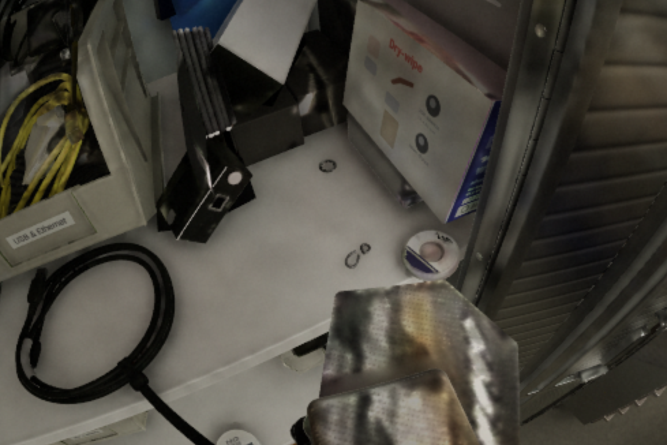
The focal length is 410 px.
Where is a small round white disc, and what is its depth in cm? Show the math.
Pixel: (442, 261)
Edges: (401, 255), (459, 255)
Size in pixels = 459 - 401 = 58 px
Real size ≈ 4.4 cm
Depth = focal length * real size / size in pixels = 410 * 4.4 / 58 = 31.1 cm
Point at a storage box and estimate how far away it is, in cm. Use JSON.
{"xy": [130, 120], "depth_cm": 30.9}
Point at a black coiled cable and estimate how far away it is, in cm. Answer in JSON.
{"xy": [25, 362], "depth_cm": 18.9}
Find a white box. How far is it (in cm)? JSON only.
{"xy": [393, 82], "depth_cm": 28.3}
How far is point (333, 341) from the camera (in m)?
0.146
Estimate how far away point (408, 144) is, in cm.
28.6
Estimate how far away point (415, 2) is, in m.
0.309
